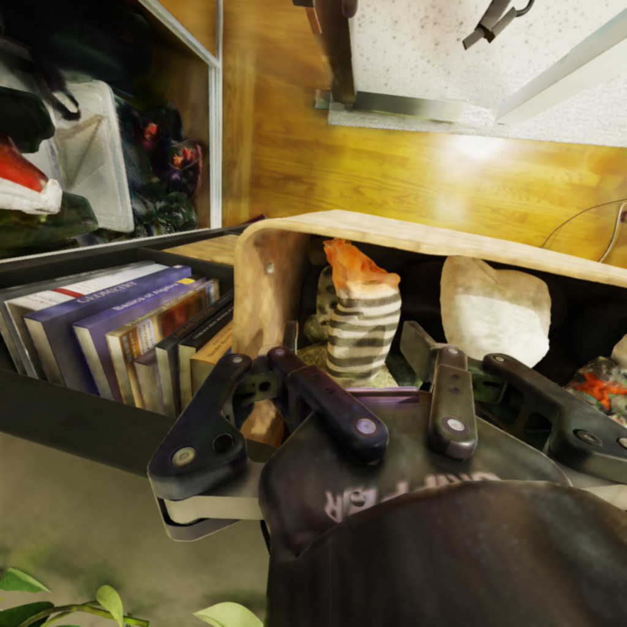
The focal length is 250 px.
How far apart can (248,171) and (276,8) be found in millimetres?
674

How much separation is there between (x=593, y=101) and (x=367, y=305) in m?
1.714

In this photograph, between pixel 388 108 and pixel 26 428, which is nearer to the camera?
pixel 26 428

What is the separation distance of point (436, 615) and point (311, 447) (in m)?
0.048

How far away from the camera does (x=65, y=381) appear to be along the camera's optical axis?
0.304 m

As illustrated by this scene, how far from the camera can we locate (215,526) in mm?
72

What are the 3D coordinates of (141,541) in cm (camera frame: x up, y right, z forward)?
(-15.1, -11.4, 16.7)

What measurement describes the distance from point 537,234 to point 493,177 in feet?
1.238

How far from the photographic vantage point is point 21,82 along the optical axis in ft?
3.524

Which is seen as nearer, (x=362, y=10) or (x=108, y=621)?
(x=108, y=621)

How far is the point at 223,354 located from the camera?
28.7 centimetres

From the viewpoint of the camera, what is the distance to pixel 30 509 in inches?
7.05

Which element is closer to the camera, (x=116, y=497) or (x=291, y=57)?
(x=116, y=497)

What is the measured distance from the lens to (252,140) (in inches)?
53.67

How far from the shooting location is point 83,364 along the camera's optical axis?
0.322 meters

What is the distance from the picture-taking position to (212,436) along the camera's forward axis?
2.82 inches

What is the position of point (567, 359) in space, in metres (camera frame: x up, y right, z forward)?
(-0.044, 0.247, 0.244)

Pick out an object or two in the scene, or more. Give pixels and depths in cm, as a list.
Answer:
- green trailing plant (18, 617): 21.5 cm
